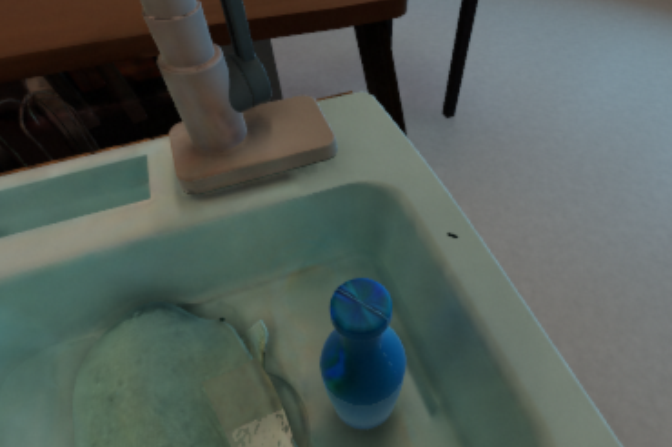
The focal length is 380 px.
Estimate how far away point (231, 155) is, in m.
0.191
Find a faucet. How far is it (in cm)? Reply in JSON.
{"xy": [276, 142], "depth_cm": 19.7}
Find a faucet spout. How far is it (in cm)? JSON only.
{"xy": [198, 95], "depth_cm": 16.7}
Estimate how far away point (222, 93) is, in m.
0.173
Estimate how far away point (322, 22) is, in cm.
28.2
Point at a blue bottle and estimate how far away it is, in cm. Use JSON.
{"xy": [345, 362], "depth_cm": 12.6}
